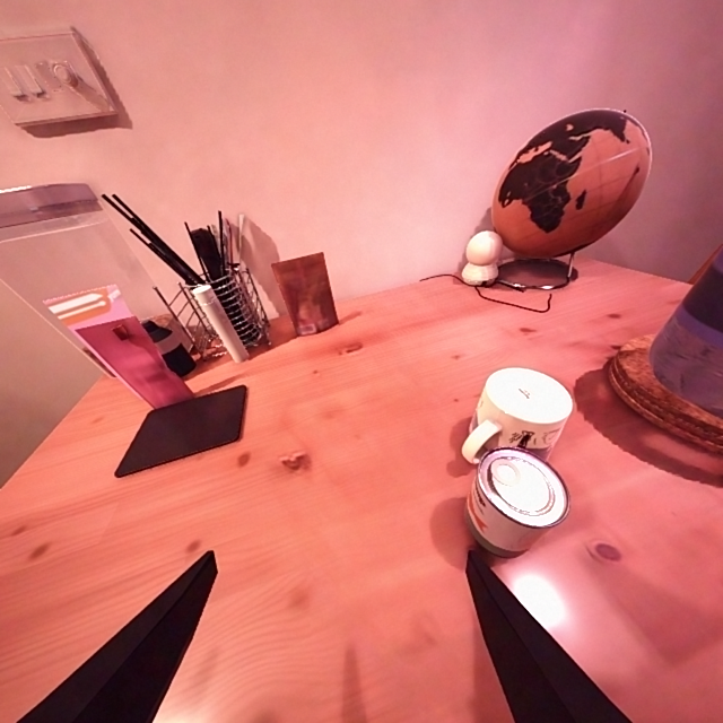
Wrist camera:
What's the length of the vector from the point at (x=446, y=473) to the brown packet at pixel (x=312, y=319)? I get 37.5cm.
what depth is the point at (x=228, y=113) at Its depth is about 39.7cm.
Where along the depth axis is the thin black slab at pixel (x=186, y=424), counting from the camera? 36.2cm or so.
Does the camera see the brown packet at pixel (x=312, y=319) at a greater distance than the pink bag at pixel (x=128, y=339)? yes
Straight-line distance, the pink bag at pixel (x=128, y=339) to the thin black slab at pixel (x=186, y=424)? About 14.2cm, straight-line.
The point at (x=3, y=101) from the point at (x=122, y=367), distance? approx 39.7cm
